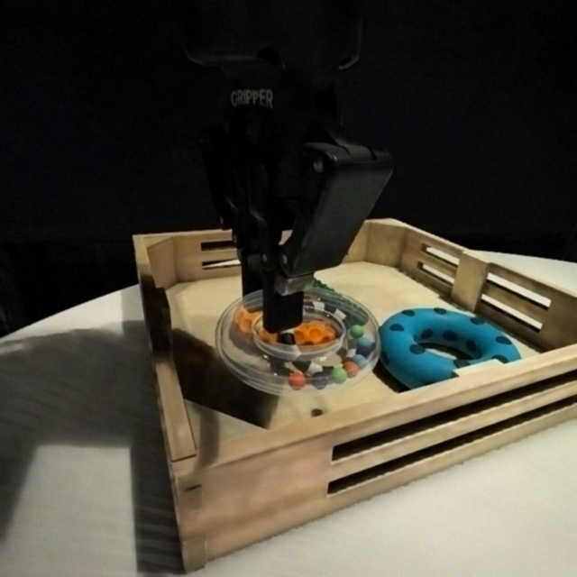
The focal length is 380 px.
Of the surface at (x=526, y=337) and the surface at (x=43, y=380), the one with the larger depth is the surface at (x=526, y=337).
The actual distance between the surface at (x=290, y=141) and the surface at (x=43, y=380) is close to 223 mm.
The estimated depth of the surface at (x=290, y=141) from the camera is 148 mm.
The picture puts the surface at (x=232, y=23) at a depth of 131 mm.
